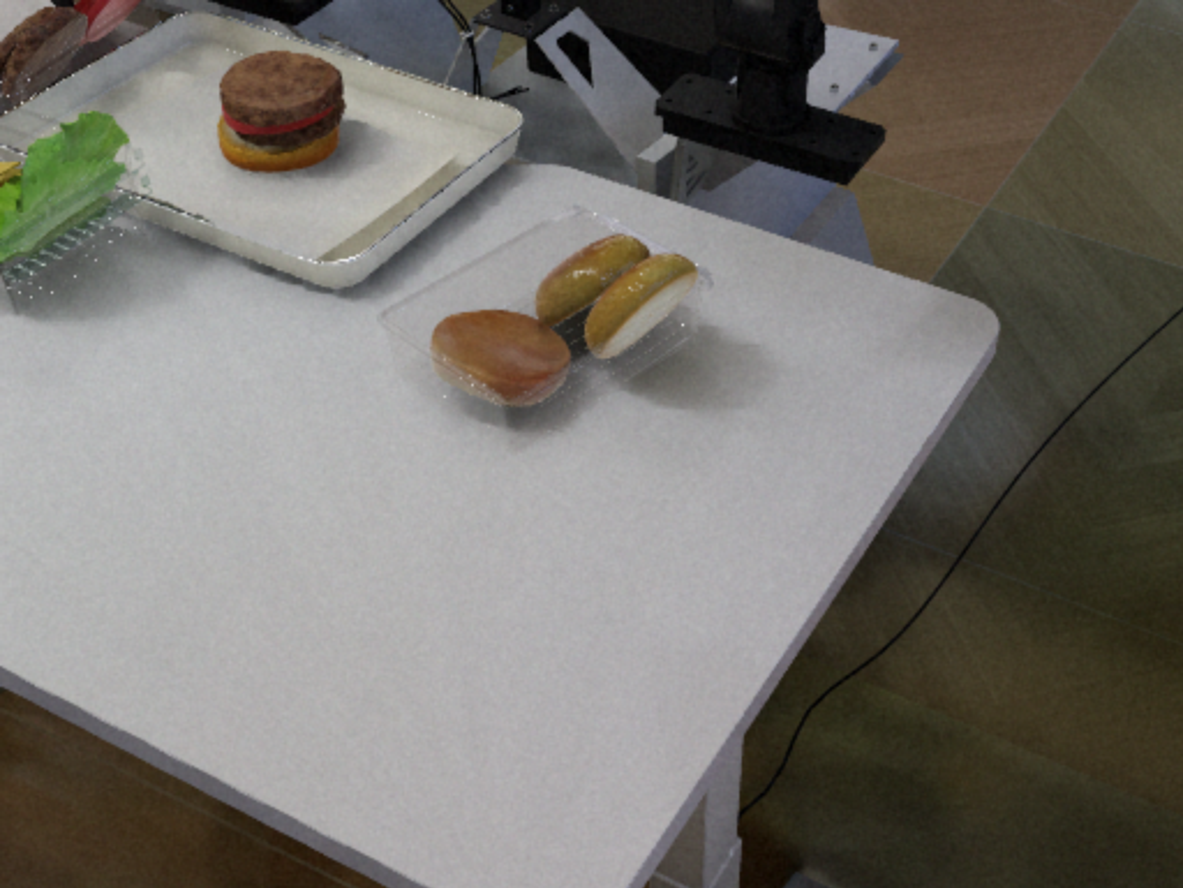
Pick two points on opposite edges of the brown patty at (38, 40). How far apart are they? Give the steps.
Physical size ≈ 6.9 cm
Endpoints: (9, 60), (80, 12)
Apparent size = √((80 − 9)² + (60 − 12)²) = 86 px
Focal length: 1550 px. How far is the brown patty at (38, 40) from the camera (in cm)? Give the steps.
Distance = focal length × physical size ÷ apparent size = 1550 × 6.9 ÷ 86 = 124.4 cm
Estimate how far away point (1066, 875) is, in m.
1.757
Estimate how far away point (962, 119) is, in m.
2.967
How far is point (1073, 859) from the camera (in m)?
1.773
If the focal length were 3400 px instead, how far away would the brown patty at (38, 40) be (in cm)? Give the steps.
Distance = focal length × physical size ÷ apparent size = 3400 × 6.9 ÷ 86 = 272.8 cm
